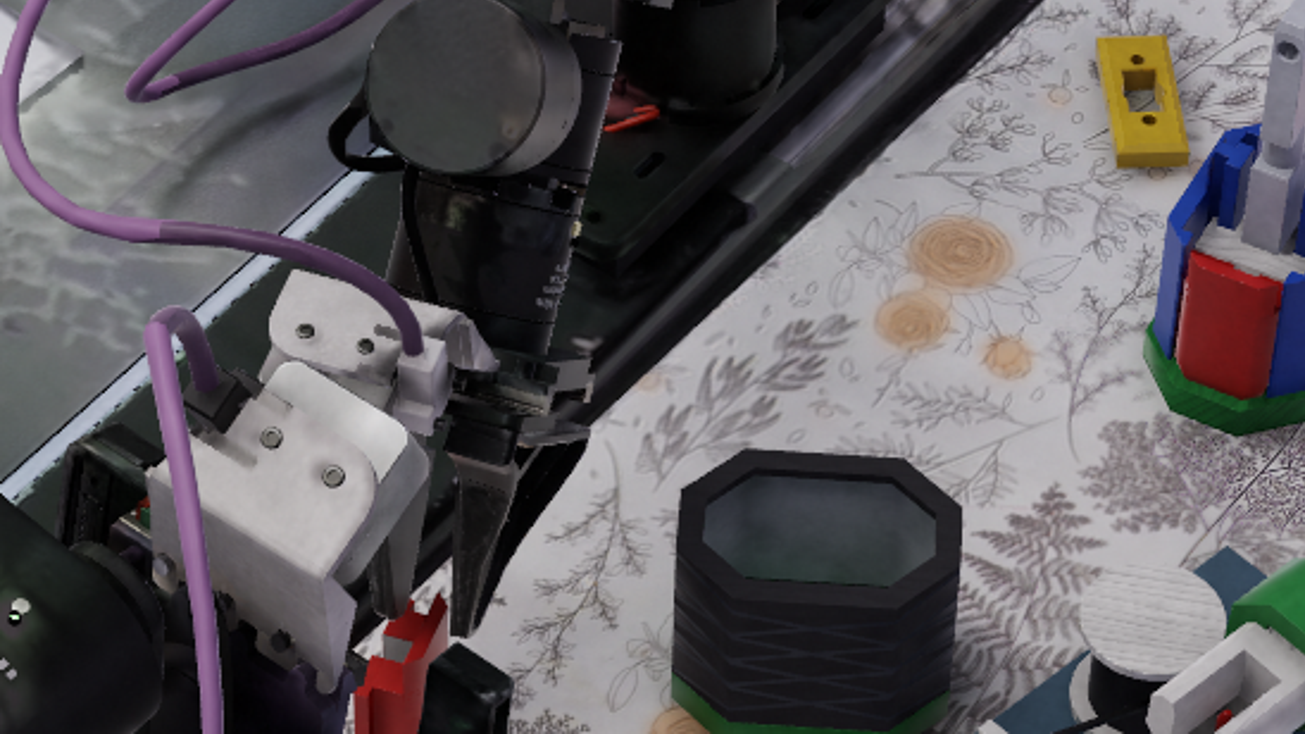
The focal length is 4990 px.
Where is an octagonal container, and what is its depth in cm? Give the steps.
Pixel: (858, 554)
Edges: (674, 589), (956, 597)
Span in pixels = sqrt((956 - 674)^2 + (597 - 589)^2) = 282 px
Real span ≈ 9.5 cm
Depth = focal length * real span / span in pixels = 4990 * 9.5 / 282 = 168.1 cm
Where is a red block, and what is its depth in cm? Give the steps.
Pixel: (1241, 308)
Edges: (1178, 319), (1276, 334)
Span in pixels = sqrt((1276 - 1178)^2 + (334 - 319)^2) = 99 px
Real span ≈ 3.7 cm
Depth = focal length * real span / span in pixels = 4990 * 3.7 / 99 = 186.5 cm
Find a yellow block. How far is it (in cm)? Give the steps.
Pixel: (1134, 53)
Edges: (1105, 108), (1178, 94)
Span in pixels = sqrt((1178 - 1105)^2 + (108 - 94)^2) = 74 px
Real span ≈ 2.9 cm
Depth = focal length * real span / span in pixels = 4990 * 2.9 / 74 = 195.6 cm
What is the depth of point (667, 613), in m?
1.757
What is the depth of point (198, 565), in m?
1.149
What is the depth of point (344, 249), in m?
1.874
